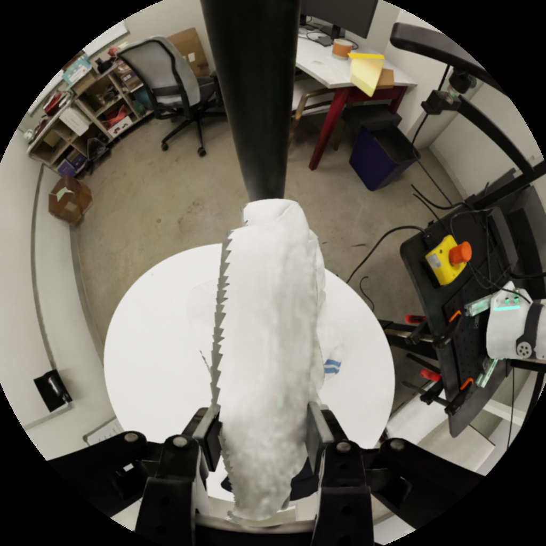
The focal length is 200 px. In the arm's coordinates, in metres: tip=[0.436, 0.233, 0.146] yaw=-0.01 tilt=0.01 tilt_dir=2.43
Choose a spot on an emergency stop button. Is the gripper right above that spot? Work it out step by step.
Emergency stop button: at (440, 253)
Spot straight below the gripper: (268, 374)
Offset right in the image ~ 0.314 m
Offset up in the image ~ 0.136 m
Image right, in the arm's axes = (cos(yaw), sin(yaw)) = (cos(-0.01), sin(-0.01)) = (1.000, -0.010)
Image up, in the arm's axes = (-sin(yaw), cos(yaw)) = (0.010, 1.000)
Move = offset right * image right + offset up * image up = 0.314 * (1.000, -0.010) + 0.136 * (0.010, 1.000) = (0.315, 0.133) m
Target = tip + move = (0.436, 0.233) + (0.315, 0.133) = (0.751, 0.366) m
Distance to move = sqrt(0.315**2 + 0.133**2) = 0.342 m
Lined up (within 0.02 m)? 0.342 >= 0.02, so no
